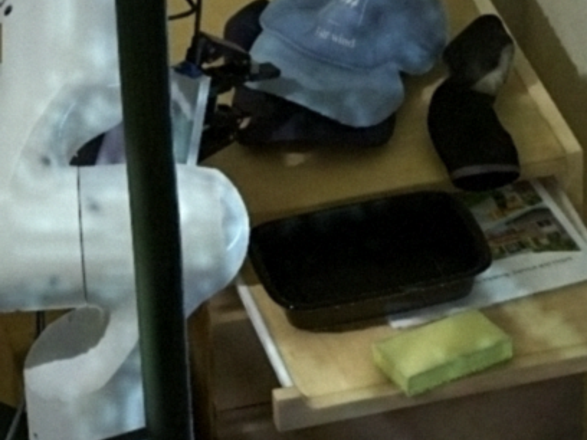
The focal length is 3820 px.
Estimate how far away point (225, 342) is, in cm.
377.3
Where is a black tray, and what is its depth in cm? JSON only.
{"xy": [354, 282], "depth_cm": 368.0}
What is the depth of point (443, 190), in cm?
378.3
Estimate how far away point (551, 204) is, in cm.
379.8
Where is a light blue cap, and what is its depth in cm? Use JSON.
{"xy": [376, 10], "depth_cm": 385.4}
